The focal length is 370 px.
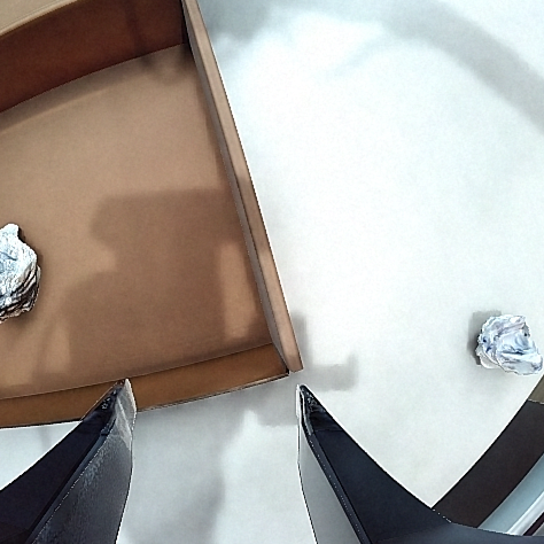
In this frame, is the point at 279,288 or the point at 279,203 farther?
the point at 279,203

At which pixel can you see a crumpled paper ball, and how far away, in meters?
(8, 282), 0.155 meters

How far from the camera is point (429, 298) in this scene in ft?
0.66

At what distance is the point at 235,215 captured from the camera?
186 mm

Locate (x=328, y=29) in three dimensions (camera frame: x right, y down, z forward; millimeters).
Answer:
(39, -151, 194)

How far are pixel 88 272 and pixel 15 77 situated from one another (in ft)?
0.41

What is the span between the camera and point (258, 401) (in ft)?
0.63

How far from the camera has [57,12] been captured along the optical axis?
0.12 meters

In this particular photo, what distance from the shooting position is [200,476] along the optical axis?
0.19 meters

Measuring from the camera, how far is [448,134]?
0.657 feet

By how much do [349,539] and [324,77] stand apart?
0.21 meters

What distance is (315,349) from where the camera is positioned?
0.20m

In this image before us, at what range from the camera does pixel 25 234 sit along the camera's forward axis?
177mm

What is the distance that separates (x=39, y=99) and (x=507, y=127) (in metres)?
0.31

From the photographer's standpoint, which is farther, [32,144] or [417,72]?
[417,72]

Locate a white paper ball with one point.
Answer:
(517, 354)

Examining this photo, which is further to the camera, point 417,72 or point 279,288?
point 417,72

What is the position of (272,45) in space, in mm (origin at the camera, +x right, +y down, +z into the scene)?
(3, -135, 191)

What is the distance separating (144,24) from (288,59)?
3.40 inches
